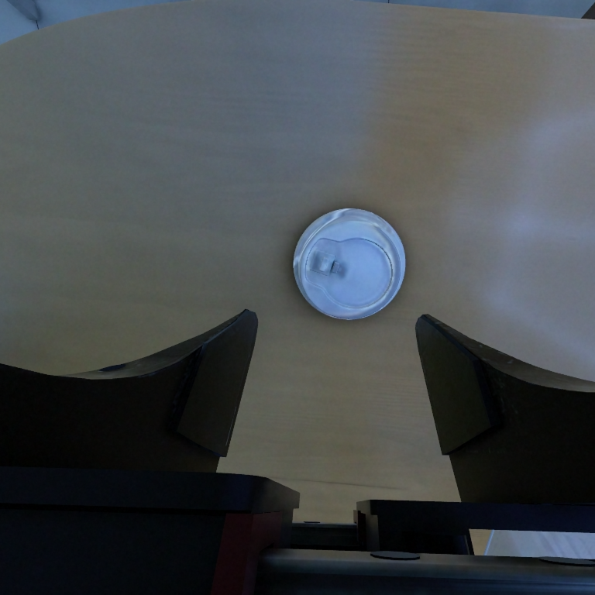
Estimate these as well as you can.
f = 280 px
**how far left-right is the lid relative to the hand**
right 0.016 metres

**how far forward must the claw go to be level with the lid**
0.051 metres

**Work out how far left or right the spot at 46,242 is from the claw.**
left 0.214 metres

